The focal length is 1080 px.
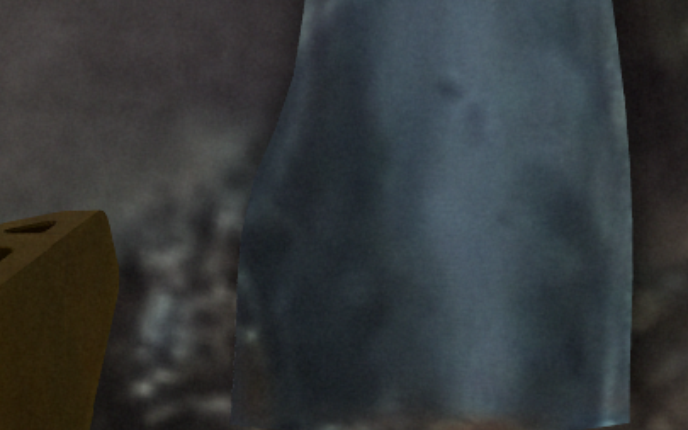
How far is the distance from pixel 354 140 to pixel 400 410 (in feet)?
0.190

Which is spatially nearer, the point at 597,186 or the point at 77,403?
the point at 77,403

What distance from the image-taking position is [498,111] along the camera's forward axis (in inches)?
6.63

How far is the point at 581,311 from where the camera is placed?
0.629 ft

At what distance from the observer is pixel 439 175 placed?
0.578 feet

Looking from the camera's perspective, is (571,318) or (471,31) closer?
(471,31)

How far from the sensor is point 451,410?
0.204 meters

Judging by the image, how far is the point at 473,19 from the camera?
160 millimetres

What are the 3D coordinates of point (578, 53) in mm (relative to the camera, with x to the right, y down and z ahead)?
(36, -25, 165)

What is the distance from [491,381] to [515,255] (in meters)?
0.029

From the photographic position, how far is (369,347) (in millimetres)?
200

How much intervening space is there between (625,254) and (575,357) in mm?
23

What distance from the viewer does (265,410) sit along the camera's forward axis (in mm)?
220

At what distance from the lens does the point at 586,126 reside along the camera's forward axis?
0.564 feet

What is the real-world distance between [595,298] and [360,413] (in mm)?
52

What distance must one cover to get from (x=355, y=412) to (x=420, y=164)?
5.9 cm

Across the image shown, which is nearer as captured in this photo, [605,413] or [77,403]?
[77,403]

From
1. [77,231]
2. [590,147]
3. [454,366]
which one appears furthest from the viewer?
[454,366]

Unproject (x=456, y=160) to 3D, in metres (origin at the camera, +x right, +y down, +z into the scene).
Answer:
(0.018, -0.009, 0.174)

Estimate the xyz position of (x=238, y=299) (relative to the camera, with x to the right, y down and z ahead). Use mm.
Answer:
(-20, 16, 209)

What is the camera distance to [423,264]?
0.186m

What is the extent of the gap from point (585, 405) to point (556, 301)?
27 mm

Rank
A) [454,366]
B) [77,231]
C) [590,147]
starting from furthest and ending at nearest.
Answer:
[454,366] > [590,147] > [77,231]
